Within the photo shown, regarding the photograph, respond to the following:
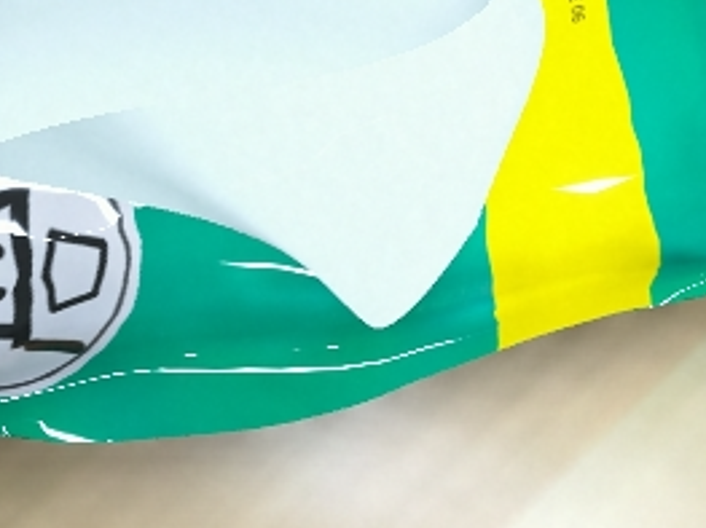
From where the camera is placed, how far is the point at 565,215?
240mm

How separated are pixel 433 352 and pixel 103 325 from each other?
46 millimetres

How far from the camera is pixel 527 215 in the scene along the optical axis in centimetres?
23.9

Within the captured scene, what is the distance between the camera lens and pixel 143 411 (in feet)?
0.804

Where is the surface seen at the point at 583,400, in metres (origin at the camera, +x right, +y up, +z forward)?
(0.037, -0.022, 0.272)

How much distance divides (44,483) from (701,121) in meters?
0.114

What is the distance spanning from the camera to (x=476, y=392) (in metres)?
0.271

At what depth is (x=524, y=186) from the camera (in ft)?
0.783

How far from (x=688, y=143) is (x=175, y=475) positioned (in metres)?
0.094

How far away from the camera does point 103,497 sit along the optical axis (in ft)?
0.884

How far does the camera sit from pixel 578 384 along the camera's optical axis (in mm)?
272

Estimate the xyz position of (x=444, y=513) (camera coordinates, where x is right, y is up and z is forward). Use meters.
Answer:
(0.014, -0.039, 0.271)

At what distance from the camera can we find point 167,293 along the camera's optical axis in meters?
0.238

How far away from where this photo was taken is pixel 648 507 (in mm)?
272

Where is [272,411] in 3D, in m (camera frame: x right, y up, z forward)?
(-0.011, -0.021, 0.246)
